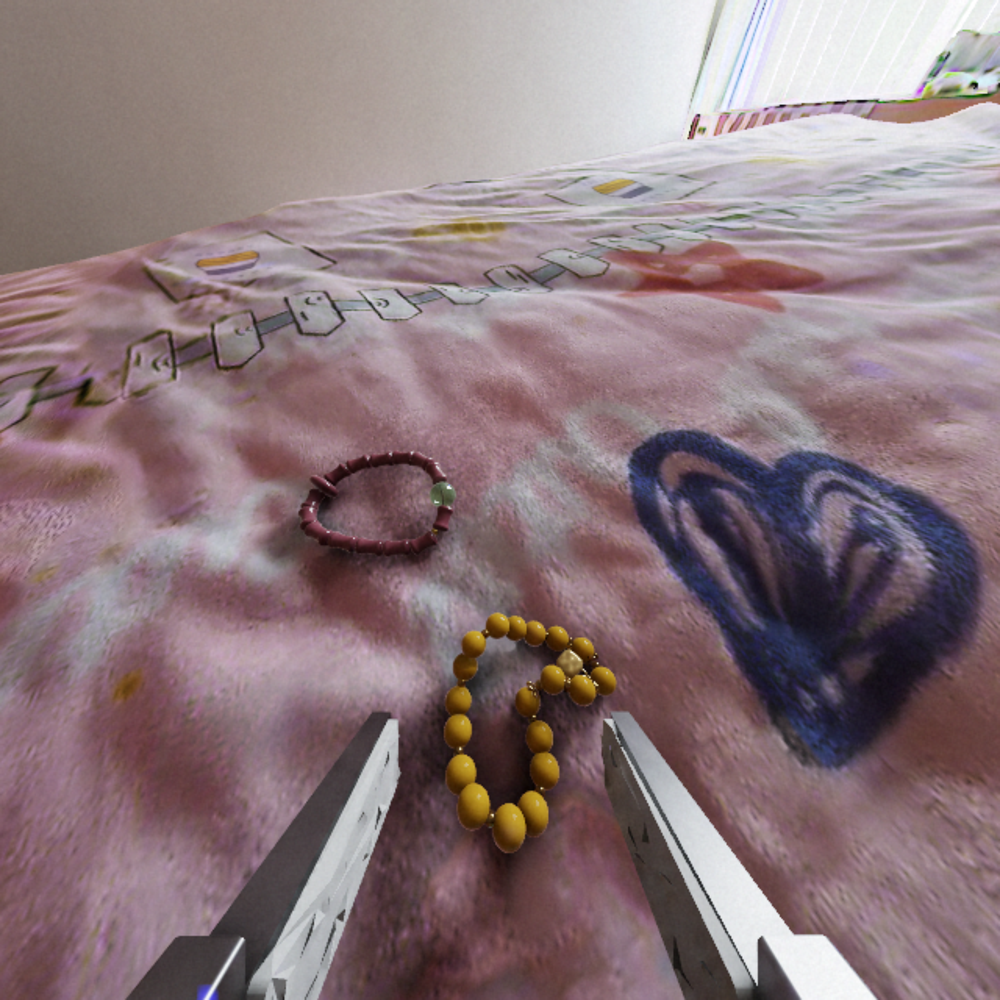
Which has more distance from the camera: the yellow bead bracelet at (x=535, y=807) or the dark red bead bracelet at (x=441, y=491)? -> The dark red bead bracelet.
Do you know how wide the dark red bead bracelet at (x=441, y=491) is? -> 3 in.
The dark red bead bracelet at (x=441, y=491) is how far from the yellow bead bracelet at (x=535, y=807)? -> 4 in.
